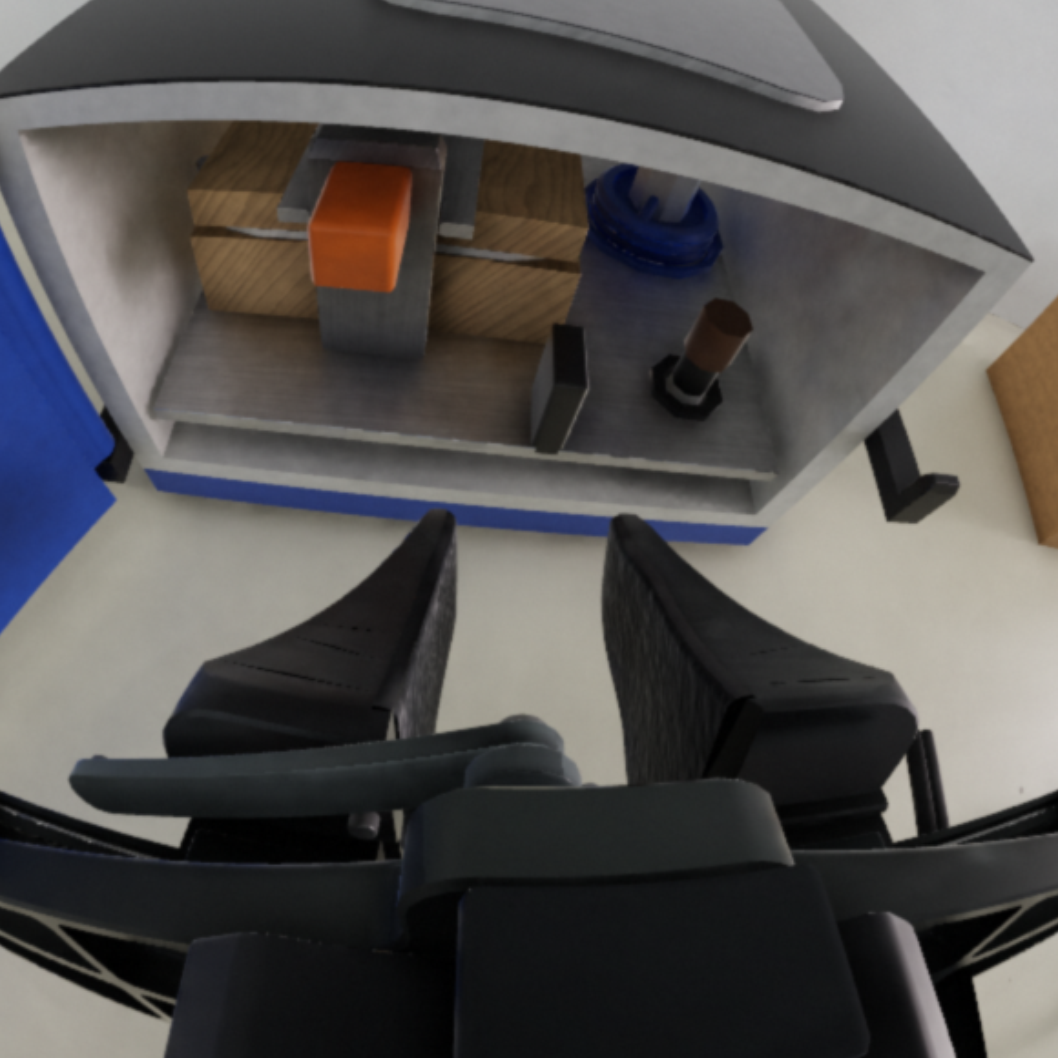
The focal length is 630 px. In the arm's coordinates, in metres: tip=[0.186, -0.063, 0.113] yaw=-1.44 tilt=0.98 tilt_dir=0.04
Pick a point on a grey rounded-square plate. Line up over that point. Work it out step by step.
Grey rounded-square plate: pixel (610, 11)
Spot straight below the gripper: (475, 664)
Offset right in the image ≈ 0.004 m
Offset up in the image ≈ 0.101 m
Image right, in the arm's axes = (cos(yaw), sin(yaw)) = (cos(-1.44), sin(-1.44)) = (0.130, -0.991)
Image up, in the arm's axes = (-sin(yaw), cos(yaw)) = (0.991, 0.130)
Move = offset right × image right + offset up × image up = 0.004 × (0.130, -0.991) + 0.101 × (0.991, 0.130) = (0.101, 0.009) m
Target = tip + move = (0.186, -0.063) + (0.101, 0.009) = (0.287, -0.054) m
Length of the move = √(0.101² + 0.009²) = 0.101 m
Lined up before moving (within 0.02 m)? 0.101 ≥ 0.02, so no
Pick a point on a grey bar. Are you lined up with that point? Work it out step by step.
Grey bar: pixel (365, 217)
Spot straight below the gripper: (475, 664)
Offset right in the image ≈ -0.043 m
Offset up in the image ≈ 0.060 m
Image right, in the arm's axes = (cos(yaw), sin(yaw)) = (cos(-1.44), sin(-1.44)) = (0.130, -0.991)
Image up, in the arm's axes = (-sin(yaw), cos(yaw)) = (0.991, 0.130)
Move = offset right × image right + offset up × image up = -0.043 × (0.130, -0.991) + 0.060 × (0.991, 0.130) = (0.054, 0.050) m
Target = tip + move = (0.186, -0.063) + (0.054, 0.050) = (0.240, -0.013) m
Length of the move = √(0.054² + 0.050²) = 0.074 m
Lined up (within 0.02 m)? 0.074 ≥ 0.02, so no
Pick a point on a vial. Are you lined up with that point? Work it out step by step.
Vial: pixel (699, 371)
Spot straight below the gripper: (475, 664)
Offset right in the image ≈ 0.060 m
Offset up in the image ≈ 0.079 m
Image right, in the arm's axes = (cos(yaw), sin(yaw)) = (cos(-1.44), sin(-1.44)) = (0.130, -0.991)
Image up, in the arm's axes = (-sin(yaw), cos(yaw)) = (0.991, 0.130)
Move = offset right × image right + offset up × image up = 0.060 × (0.130, -0.991) + 0.079 × (0.991, 0.130) = (0.086, -0.049) m
Target = tip + move = (0.186, -0.063) + (0.086, -0.049) = (0.272, -0.112) m
Length of the move = √(0.086² + (-0.049)²) = 0.099 m
Lined up (within 0.02 m)? 0.099 ≥ 0.02, so no
